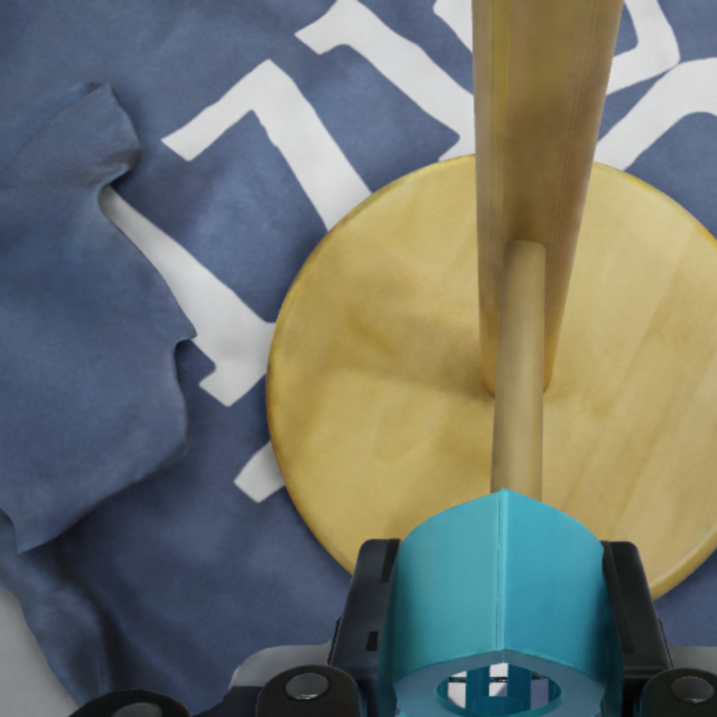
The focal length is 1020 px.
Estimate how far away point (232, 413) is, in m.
0.338
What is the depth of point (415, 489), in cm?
31.7
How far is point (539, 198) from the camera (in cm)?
19.2
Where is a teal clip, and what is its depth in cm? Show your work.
Pixel: (486, 567)
Edge pixels: (395, 621), (604, 629)
Span in pixels = sqrt((604 - 395)**2 + (629 - 621)**2) = 209 px
Physical span ~ 3.0 cm
Depth = focal length * physical span / span in pixels = 1020 * 3.0 / 209 = 14.6 cm
